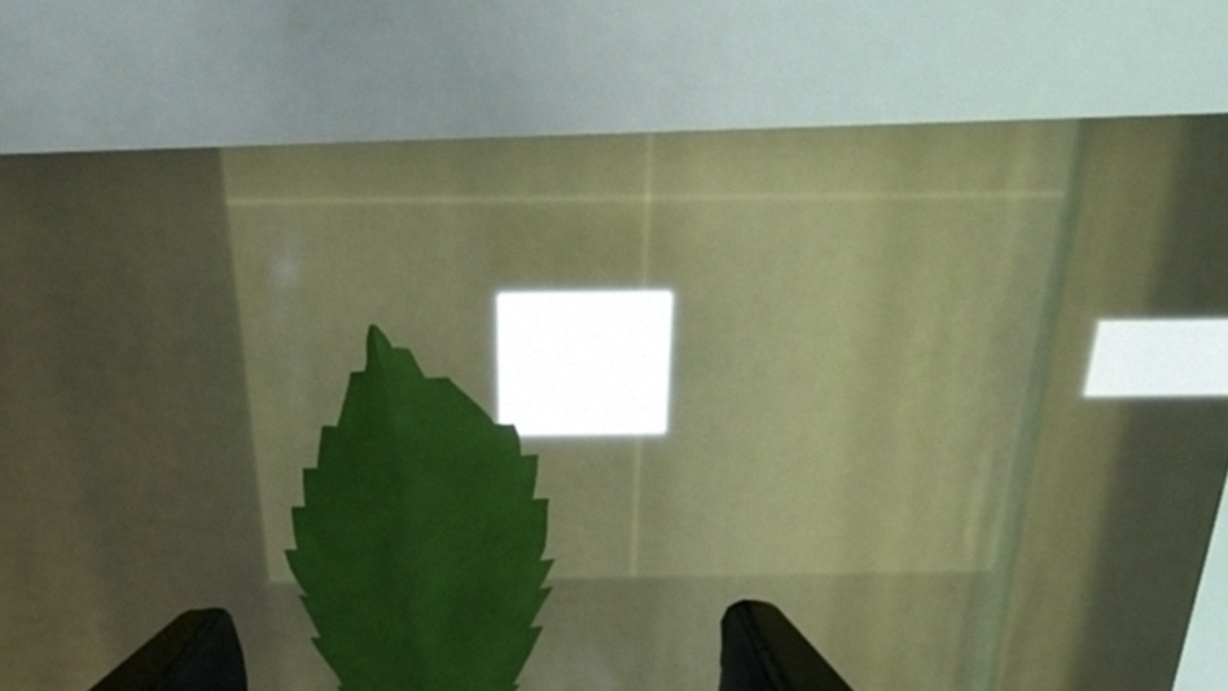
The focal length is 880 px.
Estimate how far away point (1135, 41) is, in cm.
10.7
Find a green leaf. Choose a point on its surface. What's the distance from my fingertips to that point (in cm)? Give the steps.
Where the fingertips would meet: pixel (479, 639), depth: about 10.2 cm
Green leaf: pixel (440, 569), depth: about 12.0 cm
Ahead = object depth - fingertip depth = 12.0 - 10.2 = 1.8 cm
Right of the fingertips: about -0.6 cm
Down from the fingertips: about -0.6 cm
Straight-line distance = sqrt(ahead^2 + right^2 + down^2) = sqrt(1.8^2 + (-0.6)^2 + (-0.6)^2) = 2.0 cm
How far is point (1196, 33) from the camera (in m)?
0.11
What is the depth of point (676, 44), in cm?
10.7
